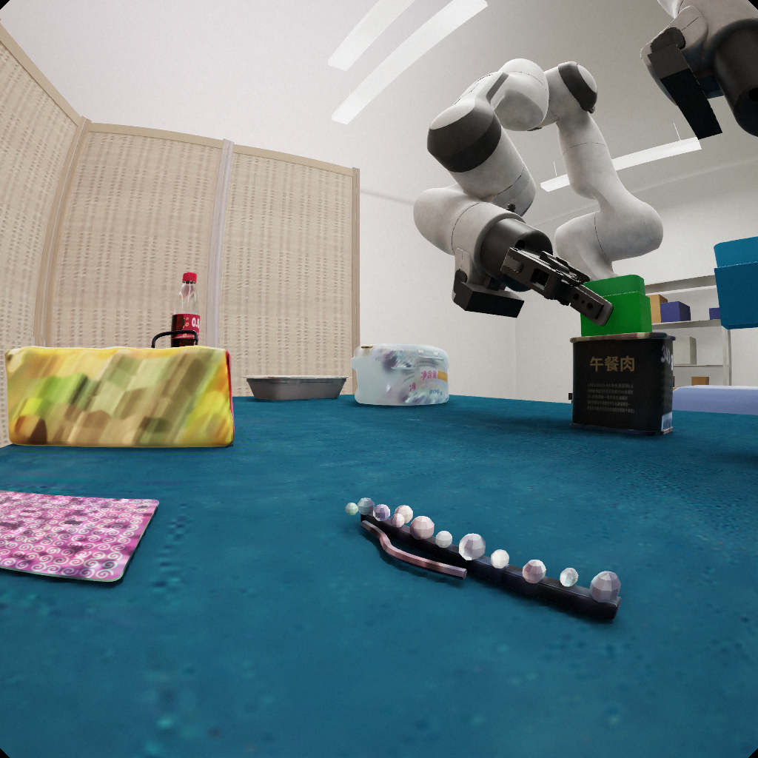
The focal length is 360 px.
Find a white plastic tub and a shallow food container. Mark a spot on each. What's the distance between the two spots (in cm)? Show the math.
White plastic tub: at (376, 373), depth ≈ 54.3 cm
Shallow food container: at (320, 391), depth ≈ 68.3 cm
Offset across the image ≈ 11.1 cm
Depth offset = 68.3 - 54.3 = 14.0 cm
Total distance = sqrt(offset across the image^2 + depth offset^2) = sqrt(11.1^2 + 14.0^2) = 17.9 cm
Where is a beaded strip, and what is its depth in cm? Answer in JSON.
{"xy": [544, 588], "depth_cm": 6.1}
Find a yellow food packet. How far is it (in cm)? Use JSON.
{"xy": [39, 378], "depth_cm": 16.4}
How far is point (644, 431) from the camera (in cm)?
23.0
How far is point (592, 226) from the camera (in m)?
0.595
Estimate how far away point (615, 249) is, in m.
0.576
